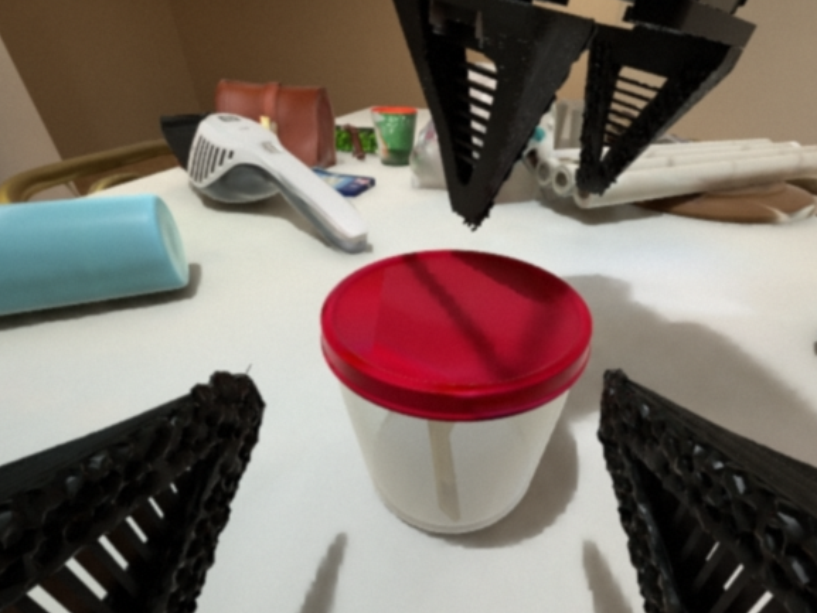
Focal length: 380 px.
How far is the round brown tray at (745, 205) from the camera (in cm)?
56.2
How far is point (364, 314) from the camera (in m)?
0.14
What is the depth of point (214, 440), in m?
0.09
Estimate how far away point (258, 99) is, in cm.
64.4
